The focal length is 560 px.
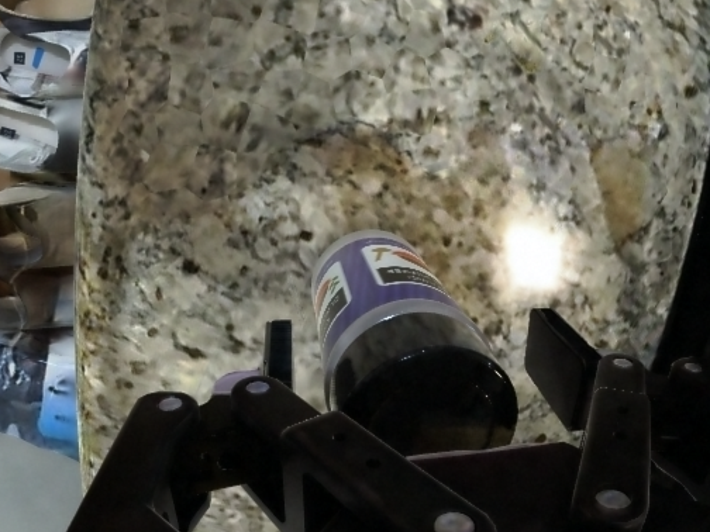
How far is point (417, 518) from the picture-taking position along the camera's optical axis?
7.3 cm

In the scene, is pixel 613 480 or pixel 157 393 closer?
pixel 613 480

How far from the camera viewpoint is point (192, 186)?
21.1 cm

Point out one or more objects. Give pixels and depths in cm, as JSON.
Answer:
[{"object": "small spice jar", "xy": [351, 297], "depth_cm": 16.2}]

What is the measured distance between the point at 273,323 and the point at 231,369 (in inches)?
3.57

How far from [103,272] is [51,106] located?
1.326 ft

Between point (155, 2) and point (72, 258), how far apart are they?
36.8 centimetres

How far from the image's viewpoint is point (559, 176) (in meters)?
0.227

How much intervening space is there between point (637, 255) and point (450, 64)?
0.411 ft

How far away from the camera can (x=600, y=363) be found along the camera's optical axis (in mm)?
125

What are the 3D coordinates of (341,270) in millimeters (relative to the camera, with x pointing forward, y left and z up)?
(188, 4, -2)

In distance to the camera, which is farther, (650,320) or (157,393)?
(650,320)

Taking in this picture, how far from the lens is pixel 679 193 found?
0.237m

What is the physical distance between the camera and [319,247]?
0.735 ft

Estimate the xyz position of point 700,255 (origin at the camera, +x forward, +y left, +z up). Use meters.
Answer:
(0.245, -0.173, 0.005)

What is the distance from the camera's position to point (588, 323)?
250 millimetres

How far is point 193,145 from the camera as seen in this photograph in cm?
20.6

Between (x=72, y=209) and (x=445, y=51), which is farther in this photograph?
(x=72, y=209)
